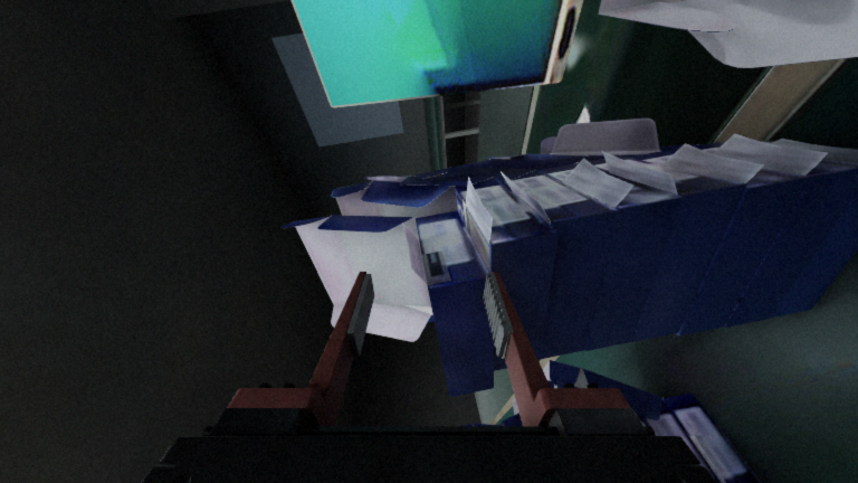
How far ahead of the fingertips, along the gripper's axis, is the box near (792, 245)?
Roughly 4.0 centimetres ahead of the tips.
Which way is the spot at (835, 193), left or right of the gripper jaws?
Right!
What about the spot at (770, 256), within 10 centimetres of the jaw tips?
no
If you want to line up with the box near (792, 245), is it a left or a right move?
Right, I think.
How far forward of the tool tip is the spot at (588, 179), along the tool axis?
That'd be 6.9 centimetres.
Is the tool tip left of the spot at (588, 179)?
yes
